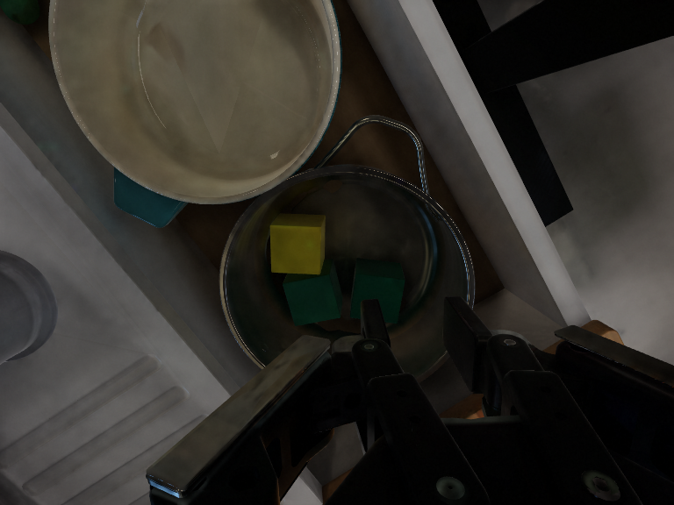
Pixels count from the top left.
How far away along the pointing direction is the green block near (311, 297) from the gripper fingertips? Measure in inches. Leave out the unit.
2.7
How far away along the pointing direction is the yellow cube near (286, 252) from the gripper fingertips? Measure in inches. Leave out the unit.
2.7
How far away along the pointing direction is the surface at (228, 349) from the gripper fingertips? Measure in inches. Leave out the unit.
2.0
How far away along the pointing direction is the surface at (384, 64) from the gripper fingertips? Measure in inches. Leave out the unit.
3.4
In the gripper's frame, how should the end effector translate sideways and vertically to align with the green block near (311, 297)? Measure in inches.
left by 1.8, down by 0.8
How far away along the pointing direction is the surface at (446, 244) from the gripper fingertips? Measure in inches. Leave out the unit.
3.1
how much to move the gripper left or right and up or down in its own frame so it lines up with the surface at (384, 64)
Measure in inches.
left by 0.1, up by 4.3
